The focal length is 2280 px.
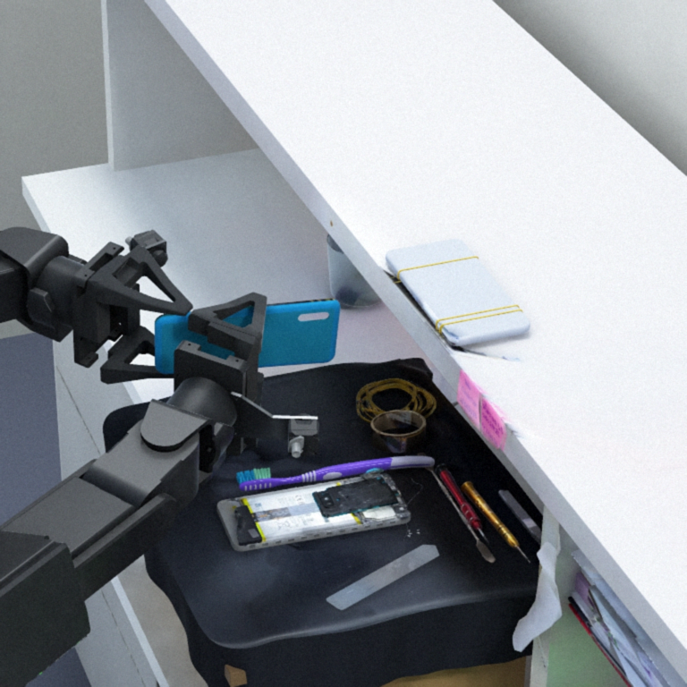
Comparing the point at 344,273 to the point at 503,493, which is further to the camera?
the point at 344,273

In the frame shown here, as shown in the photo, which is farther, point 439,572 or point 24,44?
point 24,44

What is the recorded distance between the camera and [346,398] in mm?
2138

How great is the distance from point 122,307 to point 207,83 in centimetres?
80.3

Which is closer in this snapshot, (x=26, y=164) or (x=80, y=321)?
(x=80, y=321)

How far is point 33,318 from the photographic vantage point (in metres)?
2.04

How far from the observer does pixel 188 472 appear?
6.158 feet

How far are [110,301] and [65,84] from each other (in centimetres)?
174.0

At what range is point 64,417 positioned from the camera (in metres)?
2.93

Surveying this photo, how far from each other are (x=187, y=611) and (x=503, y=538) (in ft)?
0.92

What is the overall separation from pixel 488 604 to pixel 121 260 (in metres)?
0.45

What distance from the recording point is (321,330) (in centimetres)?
201.8

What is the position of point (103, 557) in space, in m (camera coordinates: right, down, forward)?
(-0.187, 0.167, 1.777)

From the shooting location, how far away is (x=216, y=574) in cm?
191.3

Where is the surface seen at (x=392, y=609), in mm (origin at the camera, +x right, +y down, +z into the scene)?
(40, 219, 1872)

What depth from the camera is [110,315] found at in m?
2.07

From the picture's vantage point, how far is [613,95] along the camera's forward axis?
7.739 ft
